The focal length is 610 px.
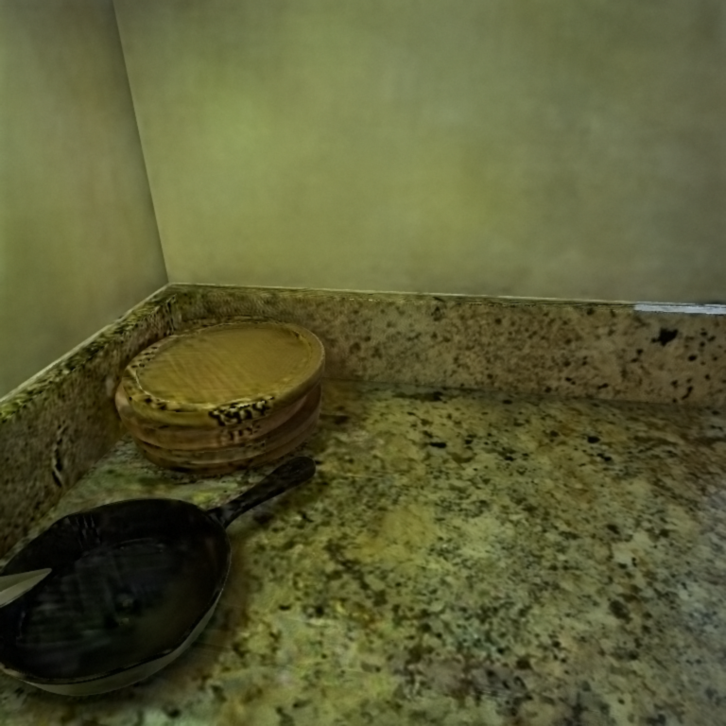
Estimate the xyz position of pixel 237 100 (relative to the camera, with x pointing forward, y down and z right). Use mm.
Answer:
(610, -261, -124)

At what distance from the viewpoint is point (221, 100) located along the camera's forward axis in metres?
0.614

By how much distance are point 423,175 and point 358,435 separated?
262 millimetres

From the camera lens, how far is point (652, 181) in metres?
0.554

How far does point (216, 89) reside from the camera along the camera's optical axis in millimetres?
610

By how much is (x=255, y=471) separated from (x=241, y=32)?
0.412 meters

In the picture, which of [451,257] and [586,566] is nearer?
[586,566]

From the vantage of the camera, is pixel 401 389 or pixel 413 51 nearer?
pixel 413 51

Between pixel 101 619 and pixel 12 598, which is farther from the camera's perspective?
pixel 101 619

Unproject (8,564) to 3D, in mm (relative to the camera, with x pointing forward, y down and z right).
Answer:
(423, 139, -245)

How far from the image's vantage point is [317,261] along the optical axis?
0.669 meters

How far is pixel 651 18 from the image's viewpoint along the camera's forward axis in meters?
0.497

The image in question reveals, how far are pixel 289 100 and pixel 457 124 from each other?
0.540 feet

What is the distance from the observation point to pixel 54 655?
391 mm

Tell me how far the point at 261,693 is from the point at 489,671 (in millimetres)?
137

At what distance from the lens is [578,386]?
64.1 cm

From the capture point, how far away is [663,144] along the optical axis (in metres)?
0.538

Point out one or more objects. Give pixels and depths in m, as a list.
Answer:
- black frying pan (111, 613): 0.419 m
